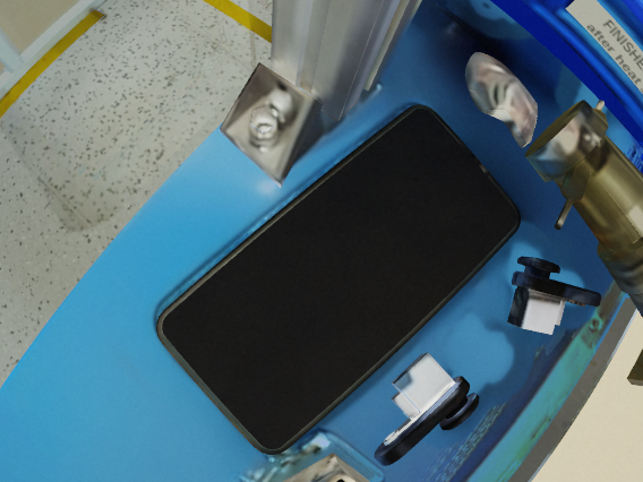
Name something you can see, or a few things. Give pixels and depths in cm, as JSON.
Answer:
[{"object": "black smartphone", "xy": [231, 336], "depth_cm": 18.1}]

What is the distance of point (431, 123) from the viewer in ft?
0.682

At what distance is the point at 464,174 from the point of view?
0.673 feet

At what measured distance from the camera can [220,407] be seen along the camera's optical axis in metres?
0.175

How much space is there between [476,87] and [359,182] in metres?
0.066

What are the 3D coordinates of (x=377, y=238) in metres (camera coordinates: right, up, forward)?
(0.024, 0.001, 0.195)

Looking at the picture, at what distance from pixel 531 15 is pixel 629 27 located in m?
0.092

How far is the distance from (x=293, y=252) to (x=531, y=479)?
0.158m

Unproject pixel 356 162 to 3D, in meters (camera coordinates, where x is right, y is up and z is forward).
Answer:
(0.016, 0.036, 0.200)

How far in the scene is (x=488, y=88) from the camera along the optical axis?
16.8 centimetres

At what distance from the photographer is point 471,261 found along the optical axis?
0.198 meters

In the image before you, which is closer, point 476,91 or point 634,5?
point 634,5

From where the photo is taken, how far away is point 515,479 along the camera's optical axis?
18.8 centimetres

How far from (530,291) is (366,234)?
82mm

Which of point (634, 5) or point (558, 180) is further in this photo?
point (558, 180)

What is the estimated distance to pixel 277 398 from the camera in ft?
0.585

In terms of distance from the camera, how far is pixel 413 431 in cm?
17.0

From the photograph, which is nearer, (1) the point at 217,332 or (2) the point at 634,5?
(2) the point at 634,5
